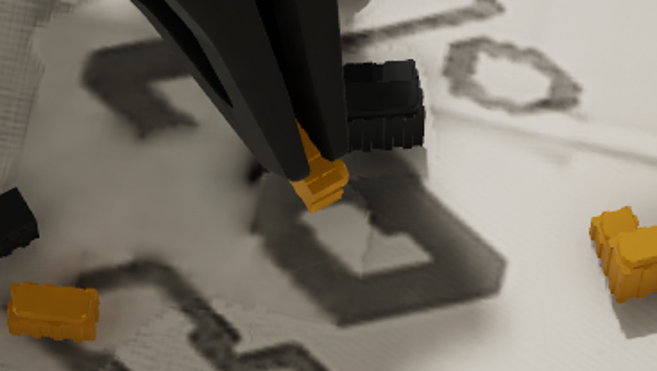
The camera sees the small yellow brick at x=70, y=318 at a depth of 50 centimetres.
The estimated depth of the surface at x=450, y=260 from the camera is 51 centimetres.
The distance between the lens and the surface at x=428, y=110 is 53 centimetres.
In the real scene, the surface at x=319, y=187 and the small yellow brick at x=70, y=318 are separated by 5 centimetres, point to point.
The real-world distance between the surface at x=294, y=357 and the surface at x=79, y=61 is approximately 7 centimetres.
